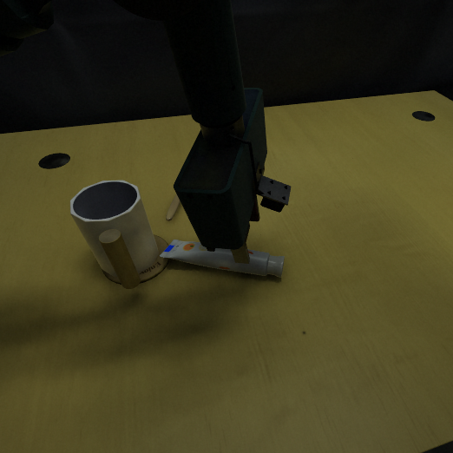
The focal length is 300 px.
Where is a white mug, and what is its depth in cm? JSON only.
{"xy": [108, 221], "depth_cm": 35.2}
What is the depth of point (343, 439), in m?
0.305
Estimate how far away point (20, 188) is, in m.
0.563
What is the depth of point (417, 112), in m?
0.826
